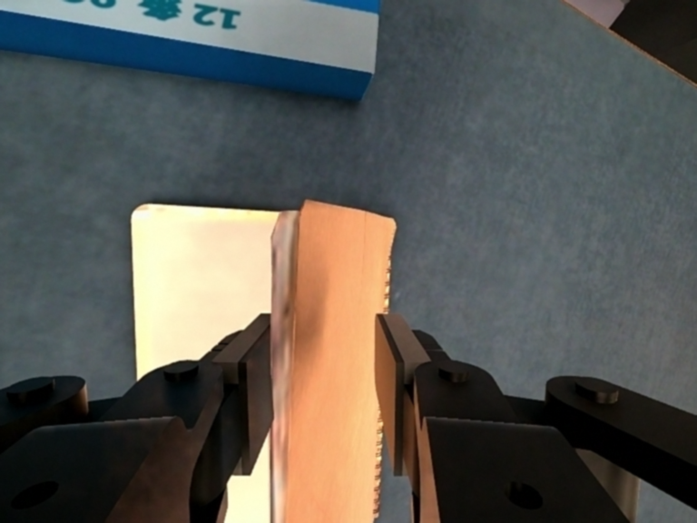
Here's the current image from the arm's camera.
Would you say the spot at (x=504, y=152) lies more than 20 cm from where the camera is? Yes.
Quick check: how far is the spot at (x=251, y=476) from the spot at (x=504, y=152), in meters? Somewhere around 0.271 m.
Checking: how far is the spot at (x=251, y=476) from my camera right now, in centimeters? About 21.7 cm from the camera.
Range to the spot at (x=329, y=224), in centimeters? It's 10.9 cm away.
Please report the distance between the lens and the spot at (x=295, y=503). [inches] That's 3.8 in.
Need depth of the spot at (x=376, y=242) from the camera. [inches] The spot at (x=376, y=242) sits about 7.3 in away.
